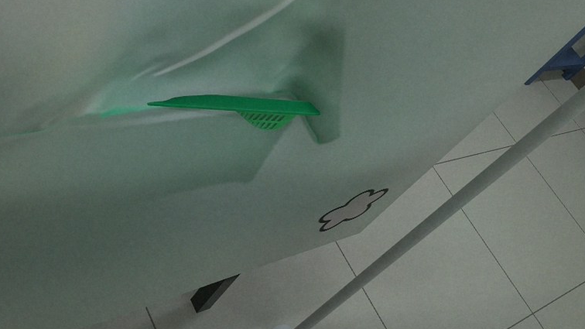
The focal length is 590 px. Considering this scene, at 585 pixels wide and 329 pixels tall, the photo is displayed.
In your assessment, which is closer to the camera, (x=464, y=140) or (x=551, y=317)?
(x=551, y=317)

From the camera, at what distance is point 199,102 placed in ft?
1.737

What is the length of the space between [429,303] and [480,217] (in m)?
0.500

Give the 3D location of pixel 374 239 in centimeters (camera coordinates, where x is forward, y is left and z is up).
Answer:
(176.6, -24.7, -22.6)

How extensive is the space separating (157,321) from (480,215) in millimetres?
1263

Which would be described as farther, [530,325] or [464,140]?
[464,140]

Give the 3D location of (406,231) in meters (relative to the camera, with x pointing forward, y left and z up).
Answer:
(1.856, -0.360, -0.210)

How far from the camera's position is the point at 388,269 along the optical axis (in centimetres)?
172.1

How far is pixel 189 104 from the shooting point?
1.716 feet

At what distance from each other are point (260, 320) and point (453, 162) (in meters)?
1.108

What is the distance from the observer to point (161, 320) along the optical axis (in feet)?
4.261

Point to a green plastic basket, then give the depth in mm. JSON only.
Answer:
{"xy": [278, 115], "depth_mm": 612}

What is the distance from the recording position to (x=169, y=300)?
1335mm

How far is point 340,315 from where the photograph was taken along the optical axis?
1537 millimetres

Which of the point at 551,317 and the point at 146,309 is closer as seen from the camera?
the point at 146,309

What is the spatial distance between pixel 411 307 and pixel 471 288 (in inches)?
11.02

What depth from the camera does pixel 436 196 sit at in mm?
2033

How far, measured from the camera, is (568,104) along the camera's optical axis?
0.804m
